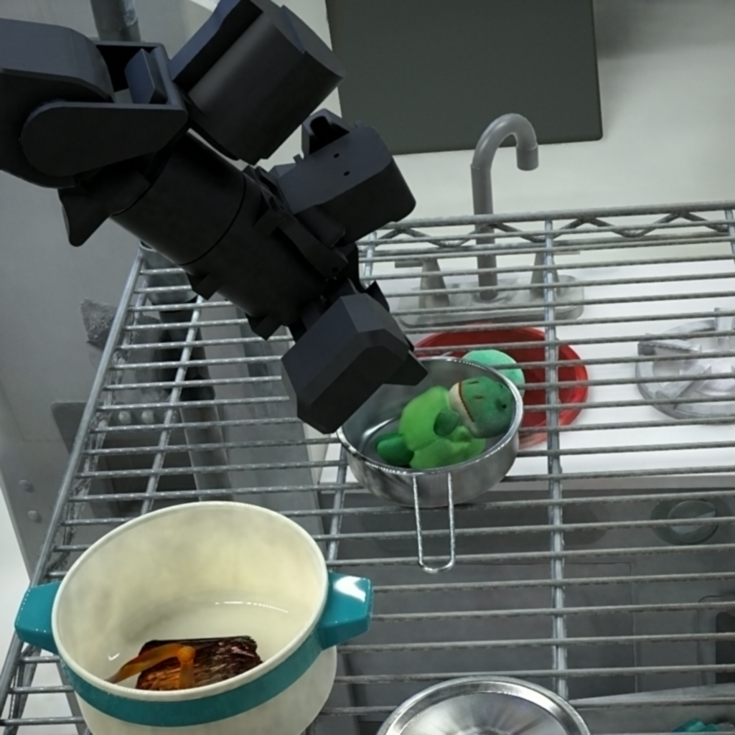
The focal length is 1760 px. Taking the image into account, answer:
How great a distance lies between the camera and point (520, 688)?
79.5 centimetres

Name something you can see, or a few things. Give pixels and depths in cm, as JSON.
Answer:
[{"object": "green plush toy", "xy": [448, 432], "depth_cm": 89.9}]

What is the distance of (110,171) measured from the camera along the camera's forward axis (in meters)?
0.84

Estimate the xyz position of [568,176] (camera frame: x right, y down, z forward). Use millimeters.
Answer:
(295, -280, 2587)

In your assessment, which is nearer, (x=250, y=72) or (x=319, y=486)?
(x=250, y=72)

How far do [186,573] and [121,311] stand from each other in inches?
10.60

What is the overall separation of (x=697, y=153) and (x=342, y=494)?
70.21 inches

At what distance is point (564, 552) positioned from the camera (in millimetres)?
868

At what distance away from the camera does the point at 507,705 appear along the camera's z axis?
79.0 centimetres

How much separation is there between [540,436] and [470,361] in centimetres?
41.9

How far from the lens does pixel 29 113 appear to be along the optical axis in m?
0.79

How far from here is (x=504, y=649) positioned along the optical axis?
1.45 m

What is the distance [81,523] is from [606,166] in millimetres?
1782

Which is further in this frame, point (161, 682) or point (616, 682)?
point (616, 682)

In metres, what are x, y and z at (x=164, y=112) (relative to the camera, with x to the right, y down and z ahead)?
(-0.092, -0.116, 0.798)

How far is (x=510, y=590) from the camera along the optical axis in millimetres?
1413

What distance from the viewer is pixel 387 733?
0.78 m

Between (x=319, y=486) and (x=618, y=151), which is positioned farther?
(x=618, y=151)
